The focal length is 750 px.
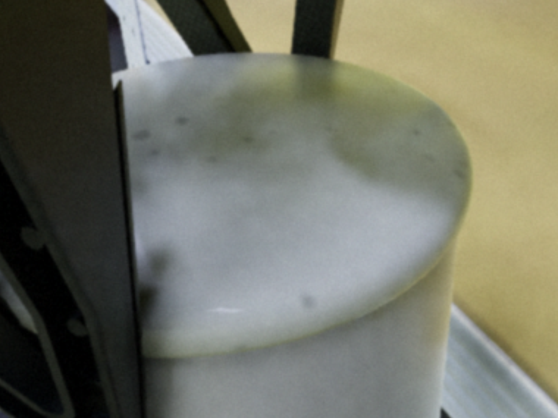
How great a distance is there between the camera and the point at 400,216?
11.3cm

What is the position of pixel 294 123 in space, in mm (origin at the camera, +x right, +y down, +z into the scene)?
(3, -15, 130)

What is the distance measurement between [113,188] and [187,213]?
32 mm

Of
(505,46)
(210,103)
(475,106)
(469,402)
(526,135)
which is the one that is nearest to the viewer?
(210,103)

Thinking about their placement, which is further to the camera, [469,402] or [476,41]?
[476,41]

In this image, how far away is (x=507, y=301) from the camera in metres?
0.23

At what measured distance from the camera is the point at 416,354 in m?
0.12

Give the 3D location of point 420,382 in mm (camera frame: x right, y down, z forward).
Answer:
(25, 30, 132)

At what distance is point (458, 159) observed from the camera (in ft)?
0.42

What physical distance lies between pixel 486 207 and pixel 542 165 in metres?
0.04

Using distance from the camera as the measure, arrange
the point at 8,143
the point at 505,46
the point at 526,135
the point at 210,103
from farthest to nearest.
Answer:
the point at 505,46 → the point at 526,135 → the point at 210,103 → the point at 8,143

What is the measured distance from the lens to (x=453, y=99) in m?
0.34

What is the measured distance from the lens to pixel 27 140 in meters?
0.06

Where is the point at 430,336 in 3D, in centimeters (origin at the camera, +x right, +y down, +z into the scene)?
(2.6, 2.2, 12.8)

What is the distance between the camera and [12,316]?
0.11 m

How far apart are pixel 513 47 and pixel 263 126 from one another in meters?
0.29

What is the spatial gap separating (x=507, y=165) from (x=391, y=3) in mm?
195

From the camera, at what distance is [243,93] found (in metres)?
0.14

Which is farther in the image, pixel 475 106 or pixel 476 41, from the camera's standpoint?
pixel 476 41

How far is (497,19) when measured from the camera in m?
0.42

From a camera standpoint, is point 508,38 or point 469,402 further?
point 508,38

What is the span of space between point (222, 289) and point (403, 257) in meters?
0.03

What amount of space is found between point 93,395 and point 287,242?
3.5 cm
